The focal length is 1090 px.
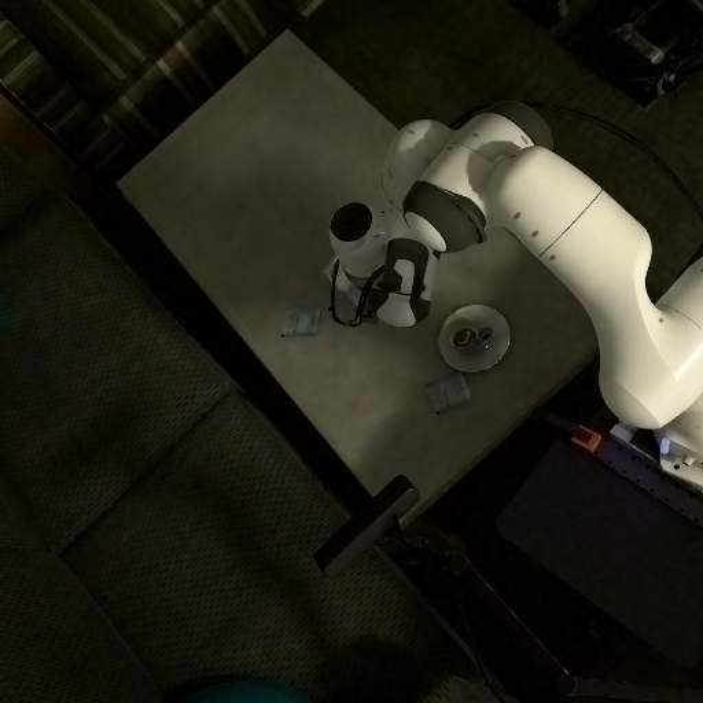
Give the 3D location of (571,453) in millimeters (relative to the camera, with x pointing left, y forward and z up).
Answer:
(-341, 1681, -158)

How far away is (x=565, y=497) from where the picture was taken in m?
1.660

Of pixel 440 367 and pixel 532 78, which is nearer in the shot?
pixel 440 367

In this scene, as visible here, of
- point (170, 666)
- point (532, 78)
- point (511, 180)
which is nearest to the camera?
point (511, 180)

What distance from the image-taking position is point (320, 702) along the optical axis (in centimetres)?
197.4

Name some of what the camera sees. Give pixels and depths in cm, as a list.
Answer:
- blue cup [459,331]: 211.2 cm
- tea sachet [445,390]: 211.3 cm

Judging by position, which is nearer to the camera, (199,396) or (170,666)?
(170,666)

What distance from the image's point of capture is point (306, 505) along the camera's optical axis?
2140 millimetres

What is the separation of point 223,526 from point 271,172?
31.57 inches

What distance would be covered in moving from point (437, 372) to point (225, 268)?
0.557 m

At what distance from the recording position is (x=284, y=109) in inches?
97.93

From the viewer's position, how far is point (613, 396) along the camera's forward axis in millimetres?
1260

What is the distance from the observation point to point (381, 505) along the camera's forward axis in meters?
1.495

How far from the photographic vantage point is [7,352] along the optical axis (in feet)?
8.269

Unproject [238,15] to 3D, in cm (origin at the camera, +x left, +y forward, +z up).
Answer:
(30.8, 295.6, 91.4)

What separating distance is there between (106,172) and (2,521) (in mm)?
1137

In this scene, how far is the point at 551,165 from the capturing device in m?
1.250

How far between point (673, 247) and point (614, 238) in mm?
1405
